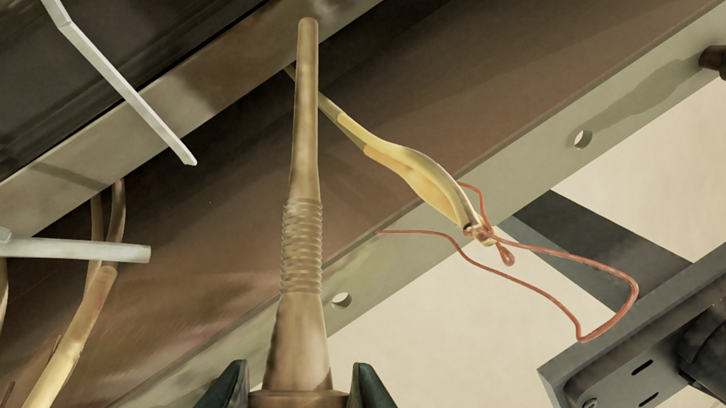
From the fingertips, the distance to the long cable length at (x=84, y=248) comes to 7.3 inches.
In its own frame, the gripper should go toward the flat bent strip at (x=134, y=99) by 3.9 inches left and 1.4 inches up.
Along the gripper's pointing direction, the flat bent strip at (x=134, y=99) lies ahead of the fingertips by 6.6 inches.
The side offset from the fingertips to the pale yellow insulated sleeves at (x=429, y=175) works out to 2.0 inches right.
In the gripper's forward direction, the gap from the tips to the pale yellow insulated sleeves at (x=429, y=175) measures 3.6 inches.
